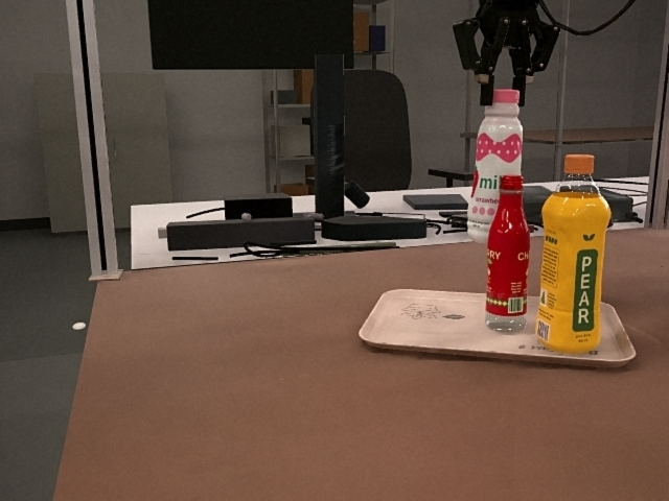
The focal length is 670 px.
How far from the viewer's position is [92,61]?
1049 mm

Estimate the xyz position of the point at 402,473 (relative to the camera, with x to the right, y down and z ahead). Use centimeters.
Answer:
(5.3, 17.4, 51.9)

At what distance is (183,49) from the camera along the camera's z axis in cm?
131.4

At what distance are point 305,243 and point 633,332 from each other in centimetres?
67.8

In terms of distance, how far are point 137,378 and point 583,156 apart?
53.1 centimetres

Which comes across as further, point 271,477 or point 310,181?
point 310,181

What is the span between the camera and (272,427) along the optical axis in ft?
1.95

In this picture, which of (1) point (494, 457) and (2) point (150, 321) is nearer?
(1) point (494, 457)

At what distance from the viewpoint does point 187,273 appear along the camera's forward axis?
1.12 metres

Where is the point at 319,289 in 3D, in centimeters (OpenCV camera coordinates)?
(-2.3, 6.0, 101.7)

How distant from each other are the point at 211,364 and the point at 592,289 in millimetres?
426

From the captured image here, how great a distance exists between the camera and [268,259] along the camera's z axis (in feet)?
3.98

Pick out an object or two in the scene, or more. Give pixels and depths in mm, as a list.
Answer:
- yellow drink bottle (563, 256): 720 mm
- beige tray (453, 325): 841 mm
- red soda bottle (508, 294): 799 mm

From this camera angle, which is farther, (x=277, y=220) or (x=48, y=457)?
(x=48, y=457)

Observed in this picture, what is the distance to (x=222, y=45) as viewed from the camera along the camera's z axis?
4.379 ft

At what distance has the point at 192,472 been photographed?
525 mm

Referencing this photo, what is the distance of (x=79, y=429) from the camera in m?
0.60

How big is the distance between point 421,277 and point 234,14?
0.67 m
